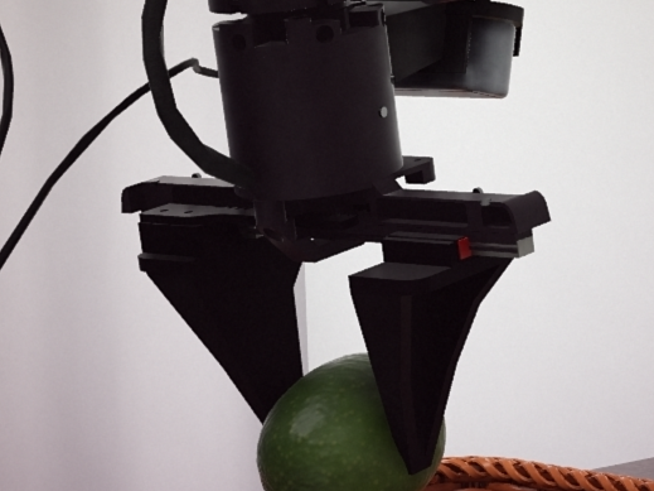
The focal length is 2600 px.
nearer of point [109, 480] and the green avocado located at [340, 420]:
green avocado located at [340, 420]
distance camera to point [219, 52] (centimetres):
85
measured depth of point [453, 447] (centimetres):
205
